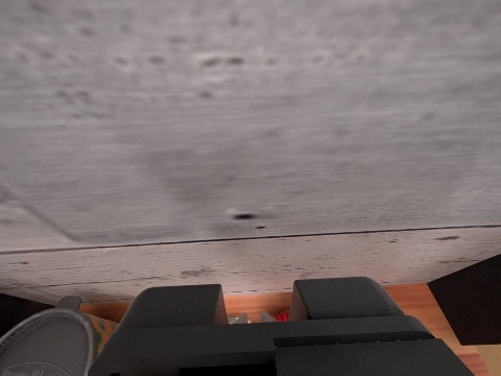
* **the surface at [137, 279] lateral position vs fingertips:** left by 0.079 m
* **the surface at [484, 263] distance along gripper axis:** 0.013 m
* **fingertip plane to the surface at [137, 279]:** 0.006 m
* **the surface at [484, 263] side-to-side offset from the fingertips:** right by 0.166 m
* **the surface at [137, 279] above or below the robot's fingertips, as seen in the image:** above
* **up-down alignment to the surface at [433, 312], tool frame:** down by 0.032 m
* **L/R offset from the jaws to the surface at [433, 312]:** right by 0.161 m
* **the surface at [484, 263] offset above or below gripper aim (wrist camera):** up by 0.032 m
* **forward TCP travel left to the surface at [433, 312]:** 0.029 m
